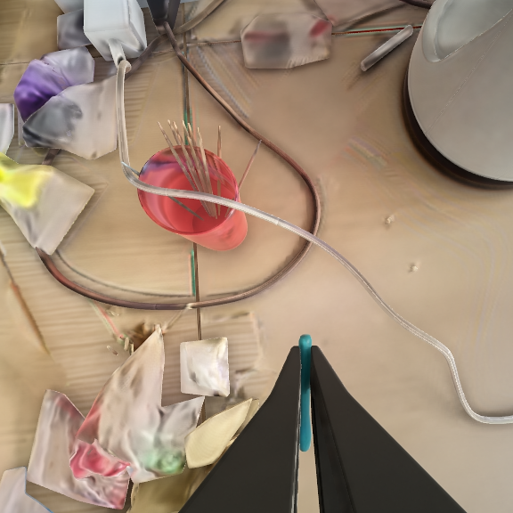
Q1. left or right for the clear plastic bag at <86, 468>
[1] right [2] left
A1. 2

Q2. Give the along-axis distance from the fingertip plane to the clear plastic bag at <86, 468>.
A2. 0.010 m

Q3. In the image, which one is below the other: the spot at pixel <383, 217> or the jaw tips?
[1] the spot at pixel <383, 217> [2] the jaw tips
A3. 2

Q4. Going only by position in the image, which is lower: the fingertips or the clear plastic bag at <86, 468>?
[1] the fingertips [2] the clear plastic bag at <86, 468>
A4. 2

